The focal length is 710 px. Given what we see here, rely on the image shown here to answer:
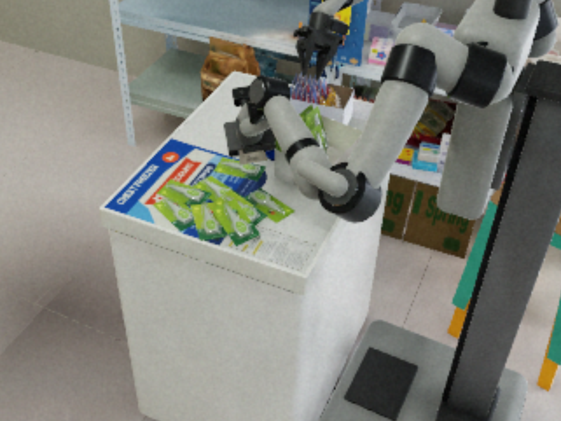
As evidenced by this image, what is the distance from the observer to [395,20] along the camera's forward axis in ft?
8.66

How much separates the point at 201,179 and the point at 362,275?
660 millimetres

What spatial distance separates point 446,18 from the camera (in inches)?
109.70

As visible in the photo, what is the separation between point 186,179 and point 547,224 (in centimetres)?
79.4

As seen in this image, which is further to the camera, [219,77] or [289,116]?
[219,77]

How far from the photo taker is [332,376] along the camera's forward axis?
2136mm

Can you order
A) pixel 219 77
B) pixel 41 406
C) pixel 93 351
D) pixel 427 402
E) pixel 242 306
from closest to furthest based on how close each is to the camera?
pixel 242 306, pixel 427 402, pixel 41 406, pixel 93 351, pixel 219 77

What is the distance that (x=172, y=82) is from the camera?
3.06 m

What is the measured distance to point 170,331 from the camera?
178.3cm

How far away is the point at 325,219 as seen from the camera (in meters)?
1.59

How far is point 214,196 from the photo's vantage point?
5.358 feet

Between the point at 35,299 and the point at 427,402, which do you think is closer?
the point at 427,402

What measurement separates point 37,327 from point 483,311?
149.2cm

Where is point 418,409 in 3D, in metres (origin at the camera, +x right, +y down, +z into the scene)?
(0.368, 0.535, 1.963)

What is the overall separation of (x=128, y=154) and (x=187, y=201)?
160.9 cm

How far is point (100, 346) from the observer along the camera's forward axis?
91.73 inches

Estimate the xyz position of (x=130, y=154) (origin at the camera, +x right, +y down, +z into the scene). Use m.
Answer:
(-0.674, -0.251, 3.135)
